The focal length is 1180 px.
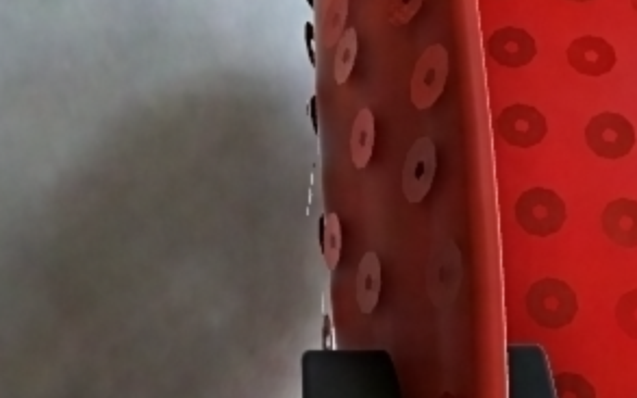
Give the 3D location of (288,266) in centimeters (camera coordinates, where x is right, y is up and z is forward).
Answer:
(-0.7, -1.5, 25.7)

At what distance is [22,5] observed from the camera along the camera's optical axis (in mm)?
196

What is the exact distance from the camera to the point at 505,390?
0.246 feet

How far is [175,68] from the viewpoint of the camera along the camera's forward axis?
0.730 feet

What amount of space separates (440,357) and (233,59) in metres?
0.16

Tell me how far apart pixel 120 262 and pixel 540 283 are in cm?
11.8

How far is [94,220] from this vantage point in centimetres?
20.6

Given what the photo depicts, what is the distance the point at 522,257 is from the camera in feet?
0.36

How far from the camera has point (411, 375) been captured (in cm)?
8.3

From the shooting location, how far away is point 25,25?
0.20 metres

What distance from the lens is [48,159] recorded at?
7.81 inches

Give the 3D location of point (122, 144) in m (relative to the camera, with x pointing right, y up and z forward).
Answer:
(-0.035, 0.010, 0.212)

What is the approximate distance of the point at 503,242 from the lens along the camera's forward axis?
0.11m

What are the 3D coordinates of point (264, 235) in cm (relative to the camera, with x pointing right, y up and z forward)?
(-1.1, -0.8, 24.6)
